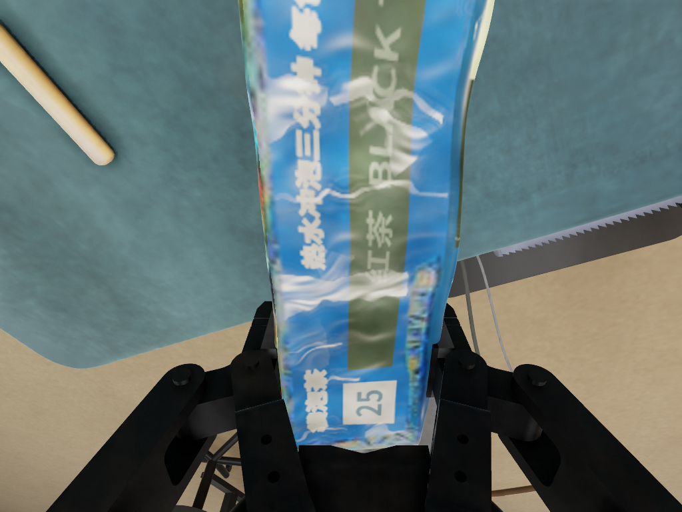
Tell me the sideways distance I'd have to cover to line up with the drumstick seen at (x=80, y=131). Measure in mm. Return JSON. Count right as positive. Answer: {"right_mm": -186}
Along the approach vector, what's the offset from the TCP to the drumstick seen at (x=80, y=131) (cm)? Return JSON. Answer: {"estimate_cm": 15.1}
